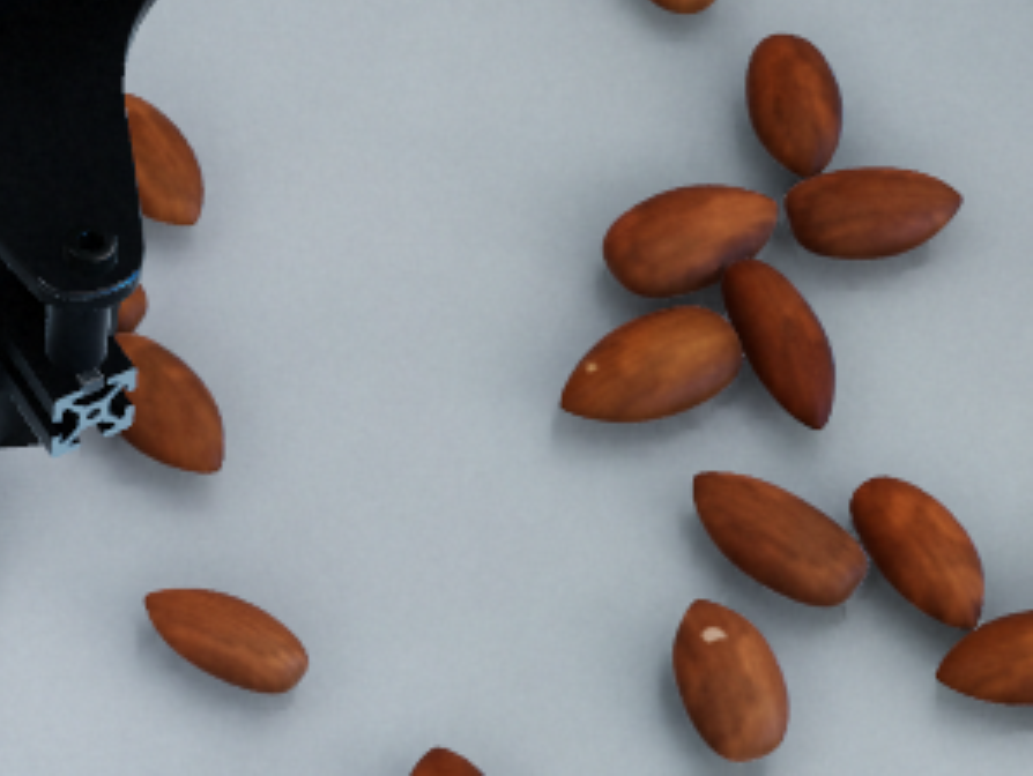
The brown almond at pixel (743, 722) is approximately 12 millimeters in width.
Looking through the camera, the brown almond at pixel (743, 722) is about 622 millimeters away.
